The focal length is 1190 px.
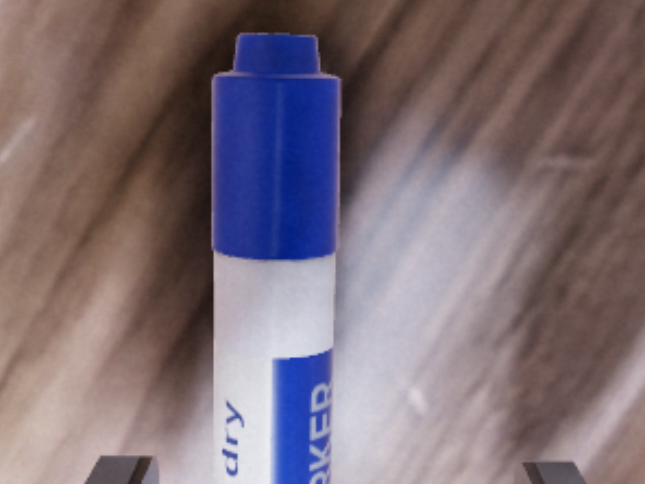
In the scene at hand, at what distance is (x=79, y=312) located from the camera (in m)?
0.175

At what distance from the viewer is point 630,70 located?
0.553ft

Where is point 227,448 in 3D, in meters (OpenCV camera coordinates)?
(-0.013, 0.028, 0.163)

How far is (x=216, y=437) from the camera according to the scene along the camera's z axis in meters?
0.166

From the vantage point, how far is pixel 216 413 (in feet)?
0.541

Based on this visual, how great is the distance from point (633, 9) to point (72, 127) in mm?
80

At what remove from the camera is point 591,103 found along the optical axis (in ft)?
0.556

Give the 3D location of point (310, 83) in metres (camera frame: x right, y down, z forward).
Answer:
(-0.002, -0.020, 0.153)

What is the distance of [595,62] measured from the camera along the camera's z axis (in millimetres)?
168

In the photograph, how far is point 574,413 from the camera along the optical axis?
0.582 feet

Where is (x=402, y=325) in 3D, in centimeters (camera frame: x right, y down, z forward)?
(1.2, 1.2, 17.5)

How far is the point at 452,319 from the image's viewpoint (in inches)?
6.89

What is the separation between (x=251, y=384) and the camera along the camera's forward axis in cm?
15.9
